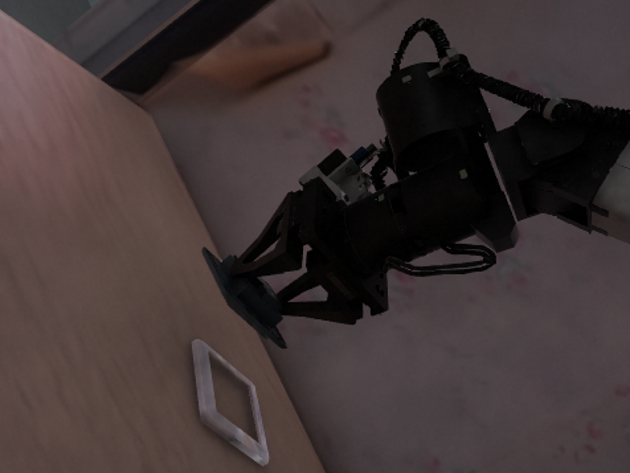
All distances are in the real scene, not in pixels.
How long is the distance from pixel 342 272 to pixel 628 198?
7.38 inches

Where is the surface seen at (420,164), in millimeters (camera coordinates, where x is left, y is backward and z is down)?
(-76, -497, -52)

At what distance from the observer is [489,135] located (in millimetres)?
442

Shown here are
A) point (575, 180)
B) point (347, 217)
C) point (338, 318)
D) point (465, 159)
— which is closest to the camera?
point (575, 180)

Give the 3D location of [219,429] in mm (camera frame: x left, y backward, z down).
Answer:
(73, -501, 148)

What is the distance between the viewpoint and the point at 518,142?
1.423 ft

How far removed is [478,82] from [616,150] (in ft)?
0.317

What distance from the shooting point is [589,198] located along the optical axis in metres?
0.417

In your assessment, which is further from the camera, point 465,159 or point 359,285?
point 359,285

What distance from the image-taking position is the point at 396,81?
1.618 feet

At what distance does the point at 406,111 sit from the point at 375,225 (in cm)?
8.4

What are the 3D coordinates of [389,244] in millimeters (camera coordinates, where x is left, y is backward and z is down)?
(-52, -475, 6)

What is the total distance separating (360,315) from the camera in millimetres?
524

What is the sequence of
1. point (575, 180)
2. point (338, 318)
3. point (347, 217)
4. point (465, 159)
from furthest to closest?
point (338, 318), point (347, 217), point (465, 159), point (575, 180)

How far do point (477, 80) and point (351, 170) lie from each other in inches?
5.46

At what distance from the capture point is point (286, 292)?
565 mm

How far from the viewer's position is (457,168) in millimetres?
454

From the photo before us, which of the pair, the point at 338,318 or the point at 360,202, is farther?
the point at 338,318

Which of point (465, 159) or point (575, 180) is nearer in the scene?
point (575, 180)

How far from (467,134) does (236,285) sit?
207 mm

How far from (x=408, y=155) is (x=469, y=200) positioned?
0.065 metres

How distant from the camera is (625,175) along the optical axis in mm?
414

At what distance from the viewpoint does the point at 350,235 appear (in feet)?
1.590
